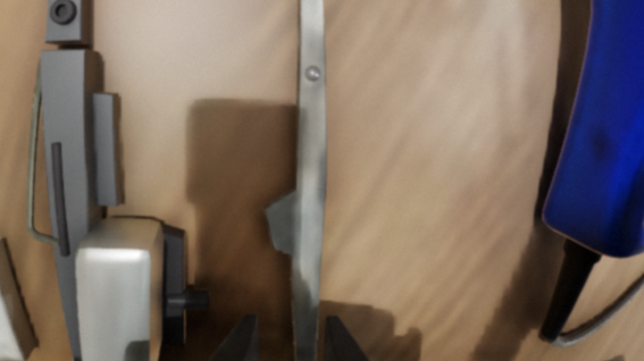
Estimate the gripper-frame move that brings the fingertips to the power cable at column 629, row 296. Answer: Measured from the fingertips in the tool frame, the power cable at column 629, row 296 lies 14.7 cm to the right, 2.3 cm down and 2.9 cm forward.
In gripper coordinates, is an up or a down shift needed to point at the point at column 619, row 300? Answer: In the gripper frame, the vertical direction toward the point at column 619, row 300 is down.
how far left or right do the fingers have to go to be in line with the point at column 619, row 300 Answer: About 14.1 cm to the right, I think.
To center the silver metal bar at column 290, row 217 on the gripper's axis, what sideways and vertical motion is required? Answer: Move 0.0 cm to the left and 2.8 cm up to align with the silver metal bar at column 290, row 217.
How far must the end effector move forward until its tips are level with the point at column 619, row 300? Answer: 3.0 cm more.
